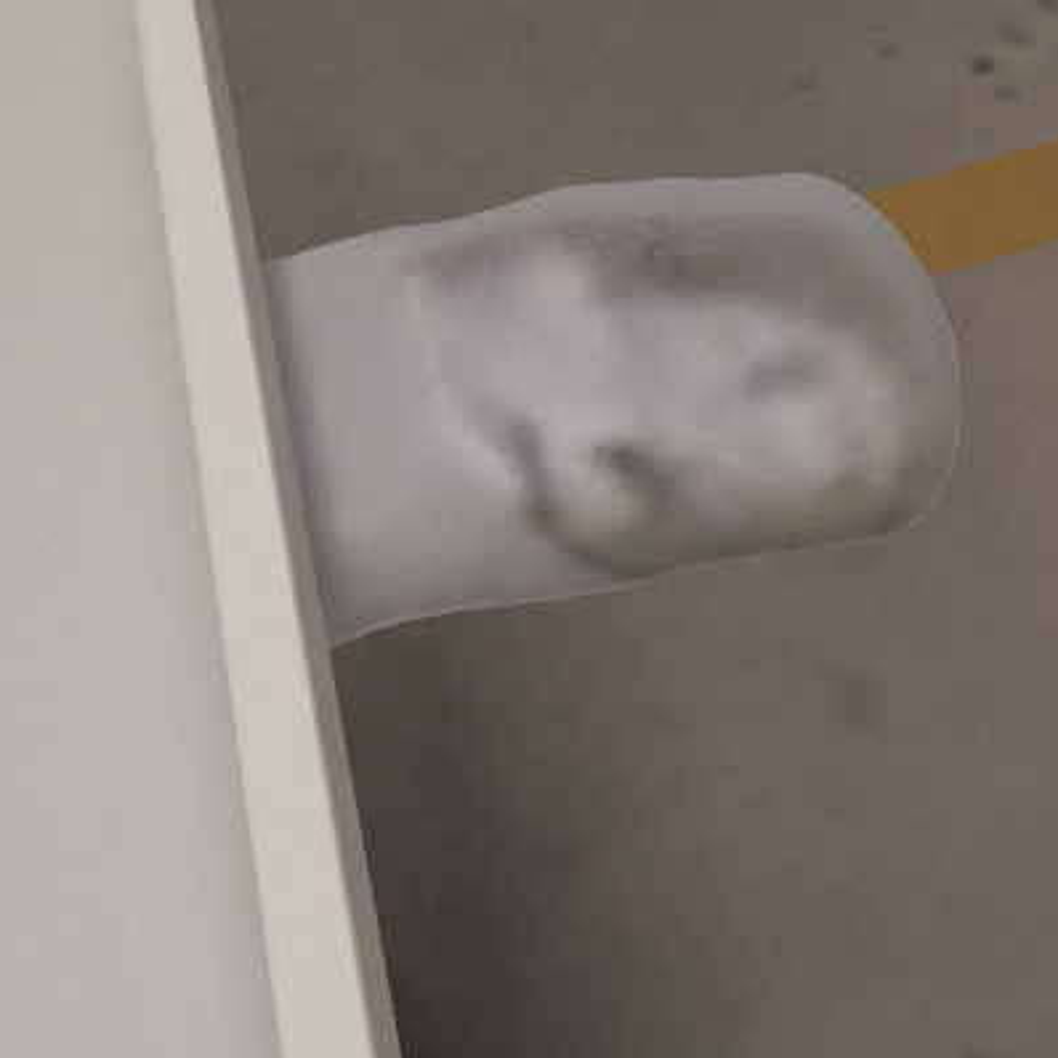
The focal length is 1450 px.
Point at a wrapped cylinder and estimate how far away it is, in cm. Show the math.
Position in the image: (570, 315)
Endpoints: (580, 186), (658, 579)
Size in pixels = √((658 - 580)² + (579 - 186)²) = 401 px
Actual size ≈ 8.7 cm
Distance from the camera = focal length × actual size / size in pixels = 1450 × 8.7 / 401 = 31.5 cm
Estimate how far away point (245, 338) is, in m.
0.269
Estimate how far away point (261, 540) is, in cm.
24.9
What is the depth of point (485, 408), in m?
0.289
